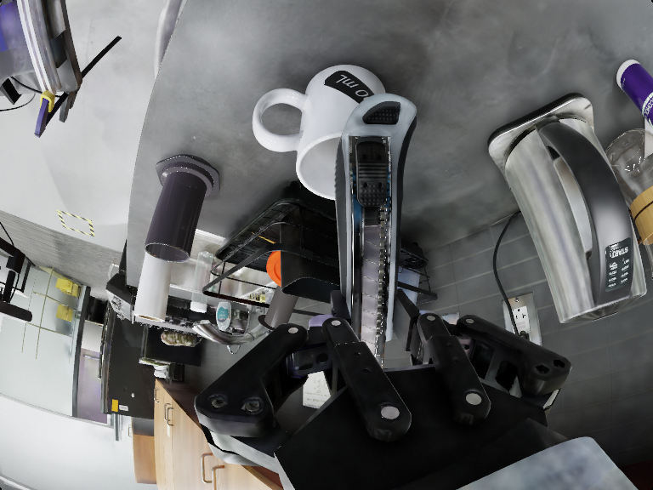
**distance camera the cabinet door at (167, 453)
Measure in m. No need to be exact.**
1.16m.

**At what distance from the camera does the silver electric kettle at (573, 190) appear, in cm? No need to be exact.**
Depth: 20cm.

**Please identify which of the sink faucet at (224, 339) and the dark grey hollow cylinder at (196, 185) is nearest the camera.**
The dark grey hollow cylinder is closer to the camera.

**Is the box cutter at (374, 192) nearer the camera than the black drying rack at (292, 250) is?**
Yes

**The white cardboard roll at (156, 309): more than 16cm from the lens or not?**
Yes

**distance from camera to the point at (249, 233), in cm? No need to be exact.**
Depth: 51cm.

